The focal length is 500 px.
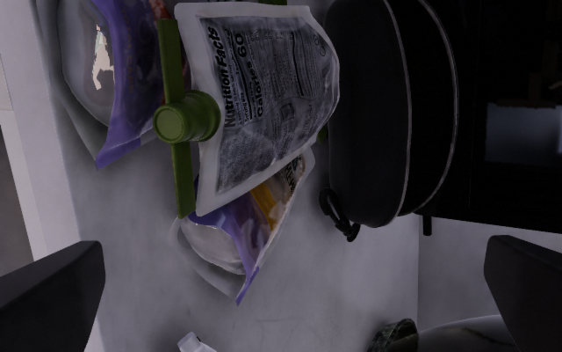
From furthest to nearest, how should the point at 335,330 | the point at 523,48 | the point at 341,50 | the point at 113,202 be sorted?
1. the point at 335,330
2. the point at 523,48
3. the point at 341,50
4. the point at 113,202

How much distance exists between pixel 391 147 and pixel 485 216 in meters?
0.119

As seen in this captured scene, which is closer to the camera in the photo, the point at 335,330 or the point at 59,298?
the point at 59,298

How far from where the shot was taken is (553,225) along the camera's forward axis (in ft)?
1.141

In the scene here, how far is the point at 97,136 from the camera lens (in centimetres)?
17.0

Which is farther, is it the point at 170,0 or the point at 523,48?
the point at 523,48

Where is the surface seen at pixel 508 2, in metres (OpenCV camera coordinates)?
(0.146, -0.111, 0.320)

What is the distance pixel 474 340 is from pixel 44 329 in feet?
1.404

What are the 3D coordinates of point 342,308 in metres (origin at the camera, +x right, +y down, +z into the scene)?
(0.050, 0.108, 0.408)

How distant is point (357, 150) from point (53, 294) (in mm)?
239

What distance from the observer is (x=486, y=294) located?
646mm

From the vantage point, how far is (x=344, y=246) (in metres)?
0.399

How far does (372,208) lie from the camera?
1.061 ft

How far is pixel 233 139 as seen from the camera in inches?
7.61

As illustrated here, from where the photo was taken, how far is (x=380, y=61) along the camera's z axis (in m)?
0.289

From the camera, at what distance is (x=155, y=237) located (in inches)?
8.33

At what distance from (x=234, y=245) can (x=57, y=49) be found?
103 millimetres
